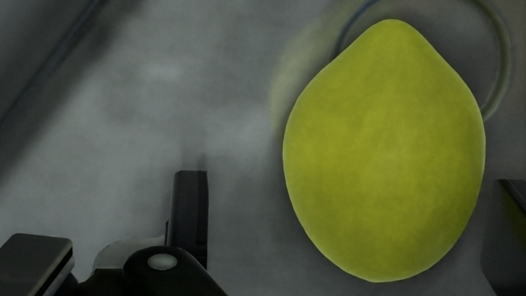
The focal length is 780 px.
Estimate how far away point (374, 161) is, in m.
0.146
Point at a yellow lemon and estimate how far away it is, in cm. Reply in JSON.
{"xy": [361, 203], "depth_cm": 14.8}
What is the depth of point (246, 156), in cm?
18.6
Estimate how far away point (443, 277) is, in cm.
19.5
